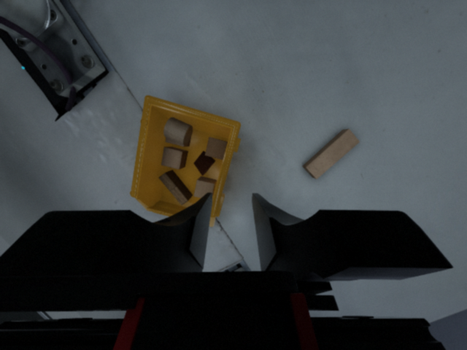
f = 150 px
**Question:** The flat dark brown wooden brick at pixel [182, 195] — depth?
**Answer:** 24.6 centimeters

**Question:** How far is it from the fingertips to the dark red block at pixel [206, 160]?
**Answer:** 11.8 centimeters

**Question:** what depth is the spot at pixel [105, 162] at
**Answer:** 27.0 centimeters

**Question:** State the distance between the gripper fingertips and the wood cube at pixel [175, 156].
**Answer:** 13.4 centimeters

